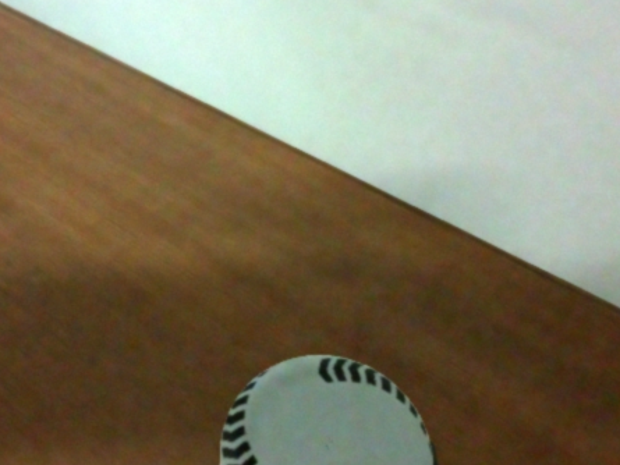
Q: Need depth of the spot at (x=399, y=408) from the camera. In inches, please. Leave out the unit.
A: 3.8
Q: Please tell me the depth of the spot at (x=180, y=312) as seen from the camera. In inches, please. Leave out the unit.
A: 12.5
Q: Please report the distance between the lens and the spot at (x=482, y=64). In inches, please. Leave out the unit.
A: 12.0
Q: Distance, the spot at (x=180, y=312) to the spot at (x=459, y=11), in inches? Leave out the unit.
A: 7.8
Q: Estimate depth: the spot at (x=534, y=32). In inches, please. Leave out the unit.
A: 11.0
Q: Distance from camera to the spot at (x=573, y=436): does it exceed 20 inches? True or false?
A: false
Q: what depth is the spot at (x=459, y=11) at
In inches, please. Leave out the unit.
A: 11.6
